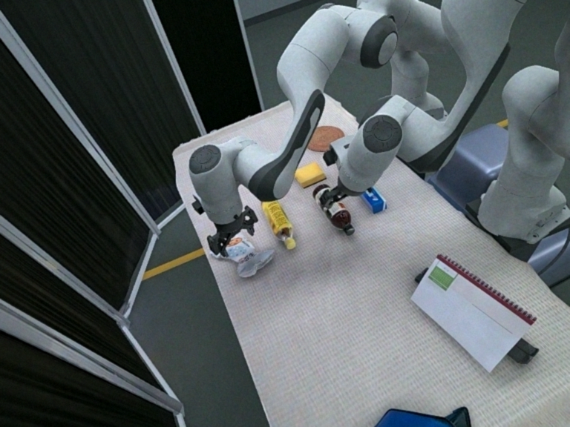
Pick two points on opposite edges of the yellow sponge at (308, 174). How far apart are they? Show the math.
True span ≈ 9.2 cm
Opposite edges: (297, 180), (322, 169)
Span in pixels = sqrt((322 - 297)^2 + (180 - 169)^2) = 27 px
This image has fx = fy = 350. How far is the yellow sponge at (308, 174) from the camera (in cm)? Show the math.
Distance from the camera = focal length * true span / span in pixels = 350 * 9.2 / 27 = 119.3 cm
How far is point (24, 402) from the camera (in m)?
0.710
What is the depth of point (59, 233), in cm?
140.2
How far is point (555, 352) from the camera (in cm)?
72.9
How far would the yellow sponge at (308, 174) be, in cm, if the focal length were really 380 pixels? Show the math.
Distance from the camera = focal length * true span / span in pixels = 380 * 9.2 / 27 = 129.5 cm
